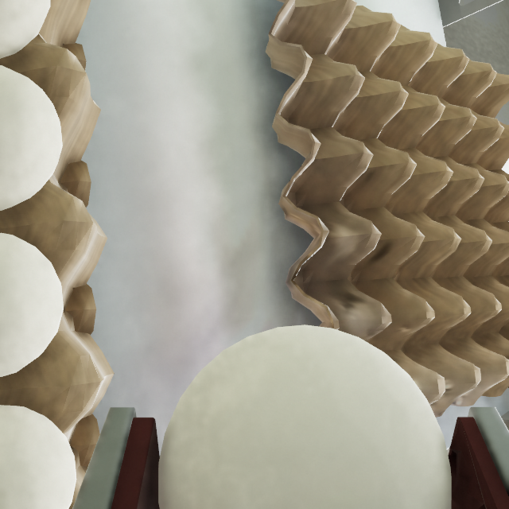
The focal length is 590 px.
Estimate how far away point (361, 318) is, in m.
0.345
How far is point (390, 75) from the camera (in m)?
0.447
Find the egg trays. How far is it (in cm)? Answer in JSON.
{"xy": [76, 301], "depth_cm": 22.1}
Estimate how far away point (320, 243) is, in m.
0.319
